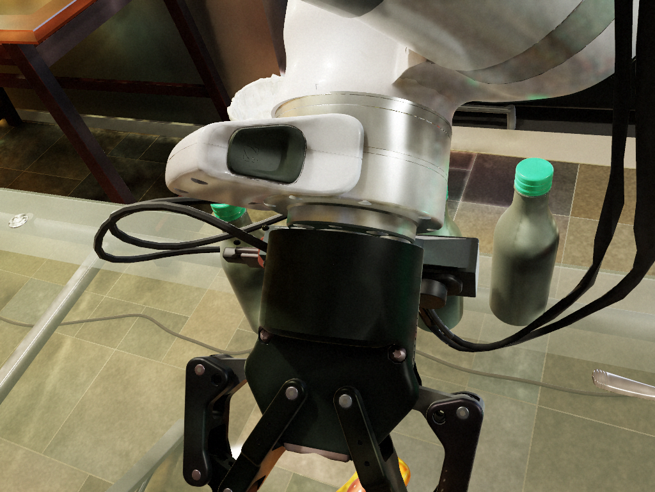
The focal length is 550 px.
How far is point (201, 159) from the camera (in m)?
0.206
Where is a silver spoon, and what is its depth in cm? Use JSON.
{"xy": [604, 382], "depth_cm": 37.2}
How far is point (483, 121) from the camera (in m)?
1.928
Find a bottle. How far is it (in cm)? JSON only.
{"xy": [528, 290], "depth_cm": 45.3}
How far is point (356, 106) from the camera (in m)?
0.232
